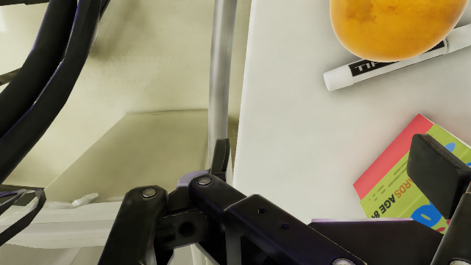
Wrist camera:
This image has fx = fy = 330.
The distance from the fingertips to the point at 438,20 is 3.9 inches.
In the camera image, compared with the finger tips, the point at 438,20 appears higher.
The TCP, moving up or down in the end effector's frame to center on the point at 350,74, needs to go 0.4 inches up.
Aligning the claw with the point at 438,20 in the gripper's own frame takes 2.8 inches right and 2.2 inches up.
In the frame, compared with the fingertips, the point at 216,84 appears higher.
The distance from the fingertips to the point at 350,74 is 4.5 inches.
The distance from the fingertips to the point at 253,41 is 5.1 inches.
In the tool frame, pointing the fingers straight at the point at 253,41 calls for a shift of 1.2 inches left and 1.3 inches up.
